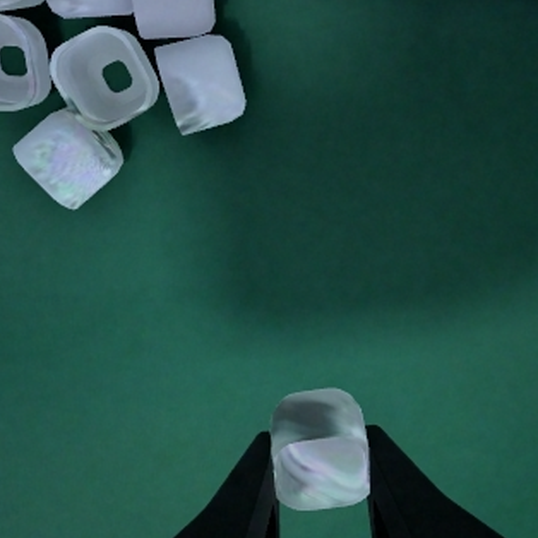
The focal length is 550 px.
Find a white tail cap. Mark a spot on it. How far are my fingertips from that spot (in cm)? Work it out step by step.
Where the fingertips would meet: at (320, 451), depth ≈ 11.7 cm
White tail cap: at (98, 108), depth ≈ 13.9 cm
Ahead = object depth − fingertip depth = 13.9 − 11.7 = 2.2 cm
Right of the fingertips ≈ -5.5 cm
Down from the fingertips ≈ -8.1 cm
Distance = √(ahead² + right² + down²) = √(2.2² + (-5.5)² + (-8.1)²) = 10.0 cm
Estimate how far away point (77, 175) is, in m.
0.131
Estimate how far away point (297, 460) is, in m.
0.122
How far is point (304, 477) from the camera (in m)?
0.119
